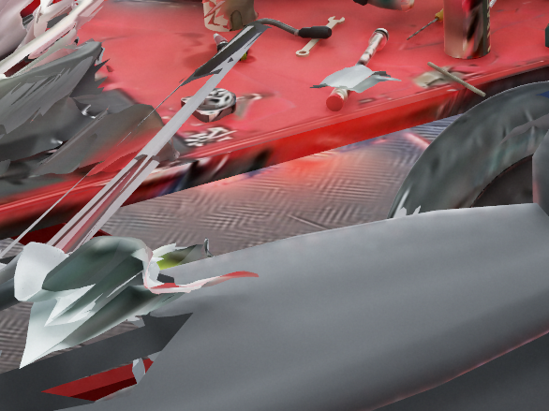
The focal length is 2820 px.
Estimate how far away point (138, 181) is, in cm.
258.6
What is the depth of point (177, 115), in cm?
264.0
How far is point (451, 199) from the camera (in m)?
3.75
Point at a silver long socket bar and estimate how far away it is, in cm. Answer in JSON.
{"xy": [375, 44], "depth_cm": 391.7}
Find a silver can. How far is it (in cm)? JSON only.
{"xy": [461, 37], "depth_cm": 387.8}
